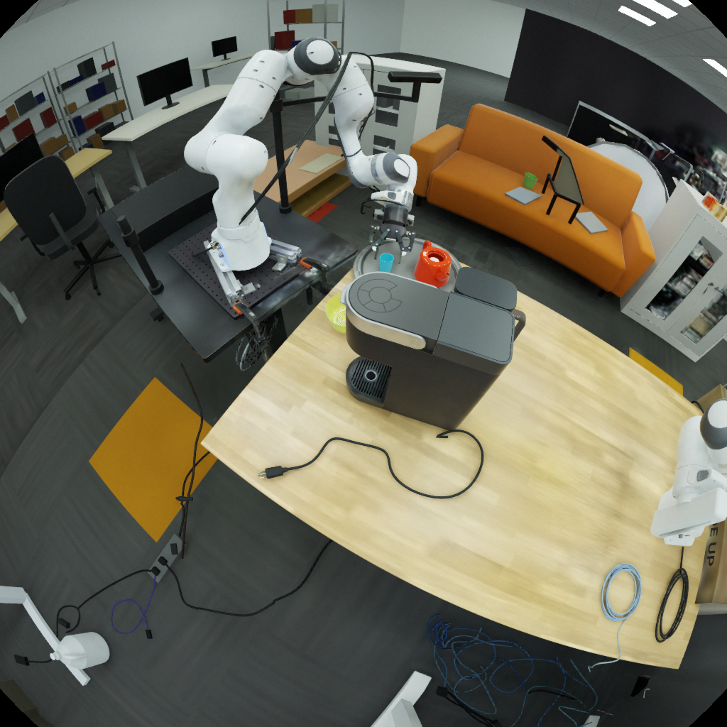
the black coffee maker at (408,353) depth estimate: 559 millimeters.
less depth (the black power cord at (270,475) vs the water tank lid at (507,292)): The water tank lid.
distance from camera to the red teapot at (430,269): 932 millimeters.
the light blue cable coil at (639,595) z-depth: 511 millimeters.
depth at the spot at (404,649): 1016 millimeters.
